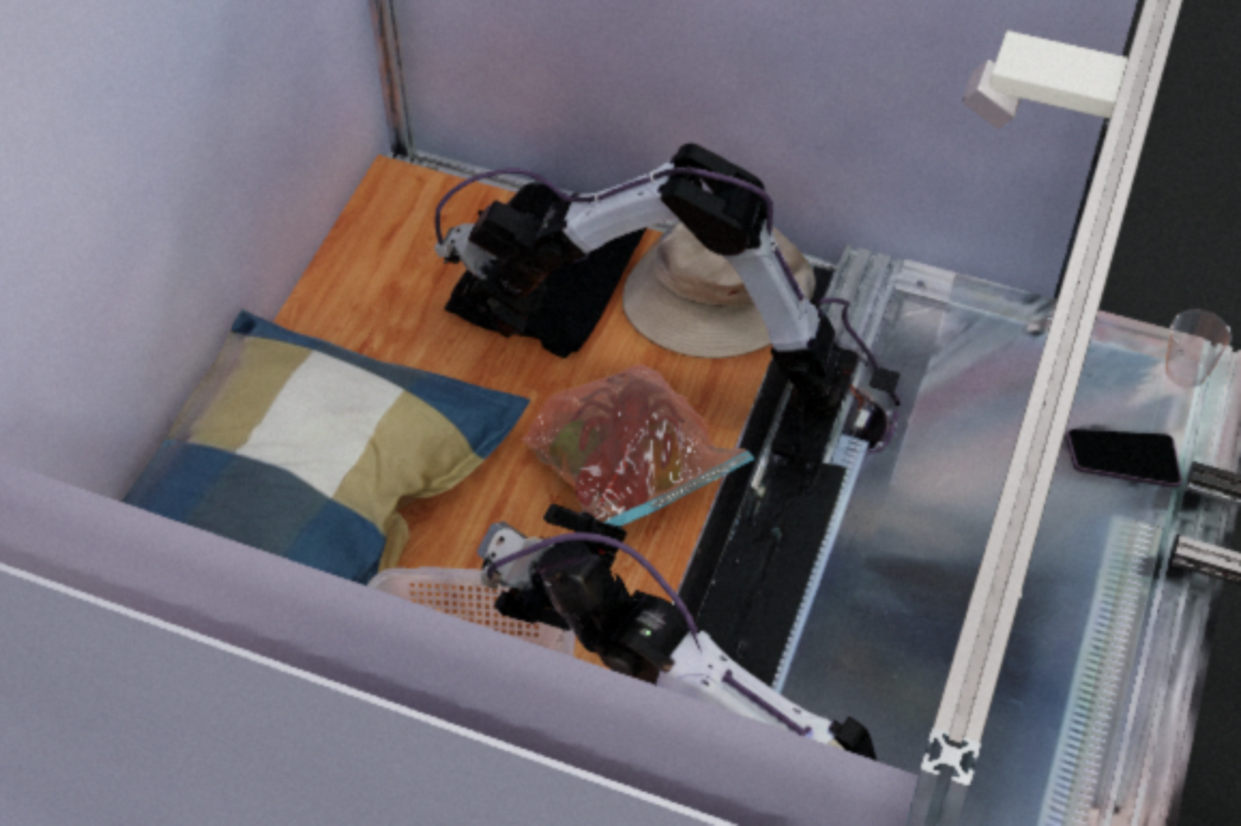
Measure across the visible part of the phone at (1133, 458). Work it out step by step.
Actual size: about 14.3 cm
Edges: (1069, 454), (1178, 461)
Size in the image = sqrt((1178 - 1069)^2 + (461 - 454)^2) = 109 px
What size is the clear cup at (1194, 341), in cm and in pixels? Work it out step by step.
Actual size: about 10.8 cm
Edges: (1170, 379), (1214, 313)
Size in the image = sqrt((1214 - 1170)^2 + (379 - 313)^2) = 79 px
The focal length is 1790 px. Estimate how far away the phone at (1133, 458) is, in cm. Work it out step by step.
Depth = focal length * actual size / size in the image = 1790 * 14.3 / 109 = 234.8 cm
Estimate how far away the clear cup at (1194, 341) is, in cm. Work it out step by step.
Depth = focal length * actual size / size in the image = 1790 * 10.8 / 79 = 244.7 cm
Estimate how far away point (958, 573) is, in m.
2.31
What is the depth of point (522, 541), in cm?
192.7
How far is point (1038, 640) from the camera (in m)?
2.25
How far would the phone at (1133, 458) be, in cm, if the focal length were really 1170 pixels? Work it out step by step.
Depth = focal length * actual size / size in the image = 1170 * 14.3 / 109 = 153.5 cm
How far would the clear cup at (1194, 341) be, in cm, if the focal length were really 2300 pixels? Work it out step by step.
Depth = focal length * actual size / size in the image = 2300 * 10.8 / 79 = 314.4 cm
